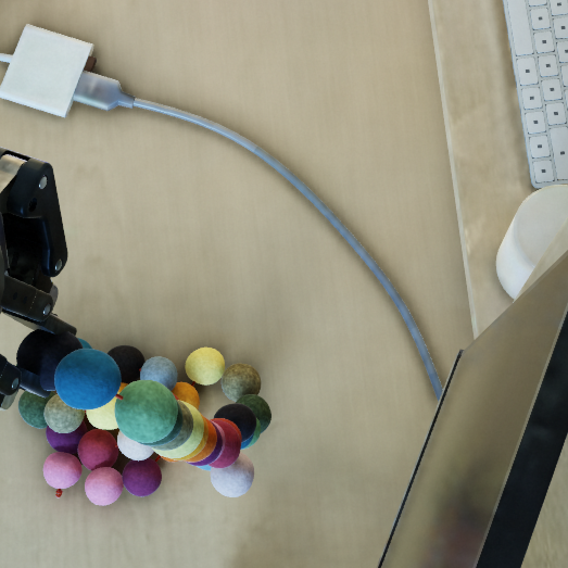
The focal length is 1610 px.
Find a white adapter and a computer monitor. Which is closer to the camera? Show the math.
White adapter: at (35, 64), depth: about 117.7 cm
Computer monitor: at (479, 408), depth: about 80.0 cm
Compare the depths: 80.0 < 117.7
Answer: computer monitor
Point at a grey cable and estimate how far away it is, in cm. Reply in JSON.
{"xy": [100, 91], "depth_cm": 117.3}
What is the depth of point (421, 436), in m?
1.132
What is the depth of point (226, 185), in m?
1.172
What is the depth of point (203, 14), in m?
1.206
